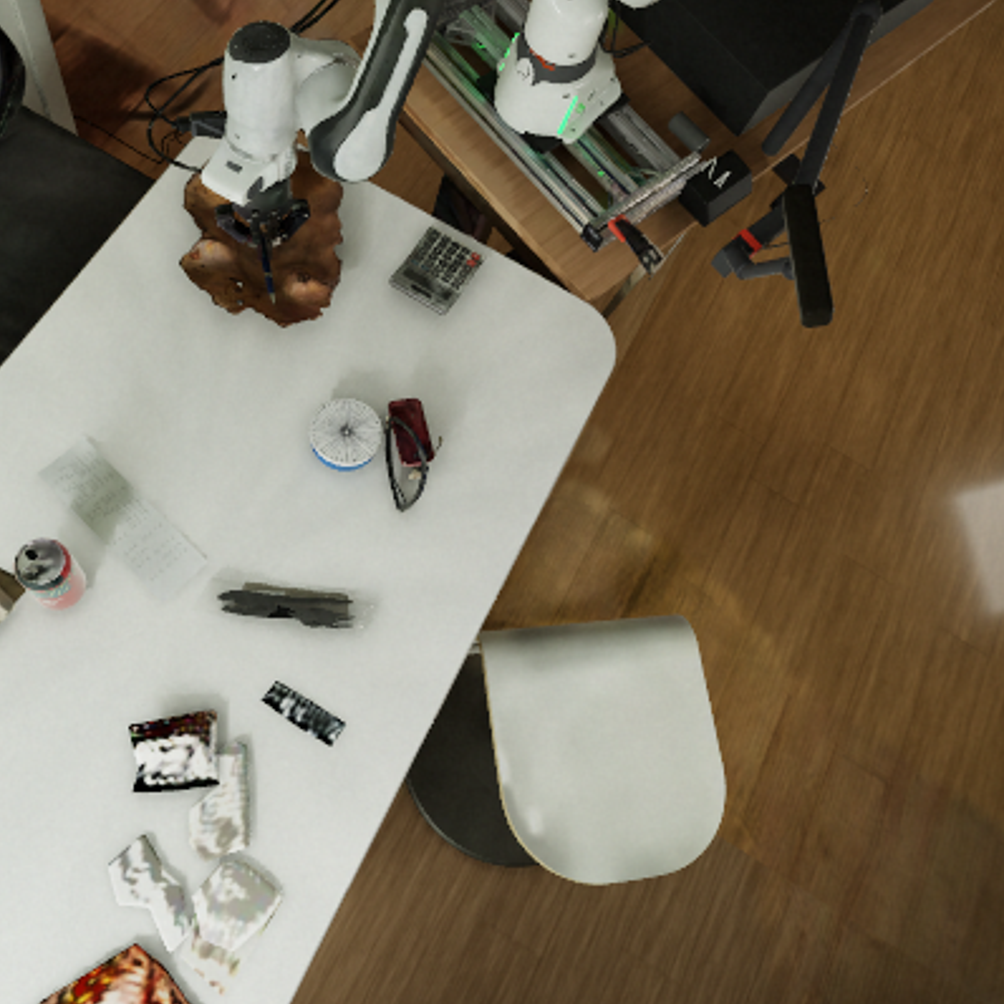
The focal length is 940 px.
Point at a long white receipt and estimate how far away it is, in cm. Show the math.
Pixel: (112, 503)
Endpoints: (60, 455), (184, 582)
Size in the image = sqrt((184 - 60)**2 + (582 - 455)**2) = 177 px
Physical size ~ 24.6 cm
Distance from the camera = focal length * physical size / size in the image = 940 * 24.6 / 177 = 130.6 cm
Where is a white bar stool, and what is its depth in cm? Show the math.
Pixel: (631, 747)
Endpoints: (550, 626), (573, 879)
Size in the image = sqrt((573 - 550)**2 + (879 - 626)**2) = 254 px
Physical size ~ 37.9 cm
Distance from the camera = focal length * physical size / size in the image = 940 * 37.9 / 254 = 140.3 cm
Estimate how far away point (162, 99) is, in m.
2.34
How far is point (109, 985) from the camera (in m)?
1.06
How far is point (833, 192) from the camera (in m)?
2.65
